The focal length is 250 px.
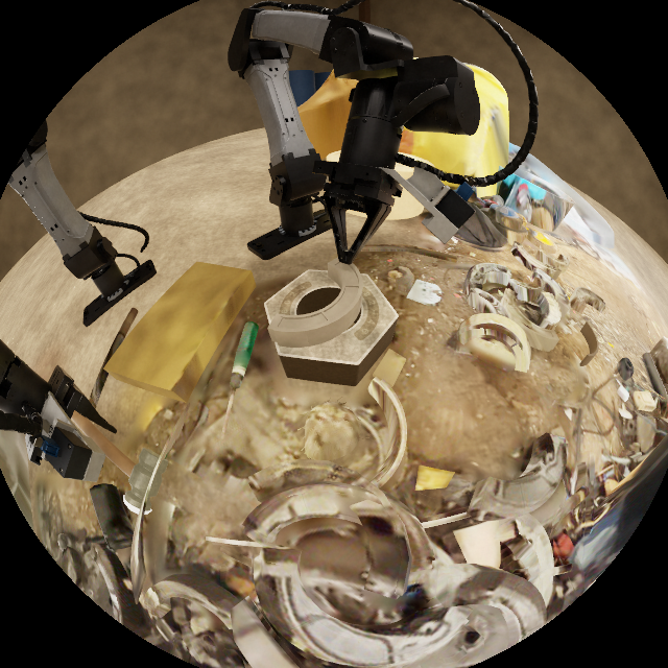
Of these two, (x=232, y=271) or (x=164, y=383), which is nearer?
(x=164, y=383)

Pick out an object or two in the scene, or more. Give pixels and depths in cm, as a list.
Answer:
- black cylinder (106, 497): 13.8 cm
- hexagonal metal block (306, 364): 23.5 cm
- yellow rectangular block (151, 353): 25.0 cm

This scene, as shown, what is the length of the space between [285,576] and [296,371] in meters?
0.19

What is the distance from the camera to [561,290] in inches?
12.36

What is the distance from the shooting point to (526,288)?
311 mm

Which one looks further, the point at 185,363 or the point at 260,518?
the point at 185,363

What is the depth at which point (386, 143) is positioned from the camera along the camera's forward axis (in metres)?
0.18

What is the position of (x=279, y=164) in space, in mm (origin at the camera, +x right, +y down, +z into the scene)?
(-84, -260, 312)

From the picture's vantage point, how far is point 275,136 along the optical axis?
29.0 centimetres

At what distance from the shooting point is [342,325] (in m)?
0.23

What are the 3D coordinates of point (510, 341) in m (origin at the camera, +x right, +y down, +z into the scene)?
(0.200, 0.009, 0.231)

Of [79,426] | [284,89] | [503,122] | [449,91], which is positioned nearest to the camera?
[449,91]

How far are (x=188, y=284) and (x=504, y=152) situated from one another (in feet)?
3.01

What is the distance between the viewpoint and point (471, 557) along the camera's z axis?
0.11 metres

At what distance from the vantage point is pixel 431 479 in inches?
6.69

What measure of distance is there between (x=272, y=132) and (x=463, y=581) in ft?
1.74

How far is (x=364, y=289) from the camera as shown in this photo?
28.1 centimetres

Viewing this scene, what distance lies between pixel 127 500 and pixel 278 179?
454 millimetres
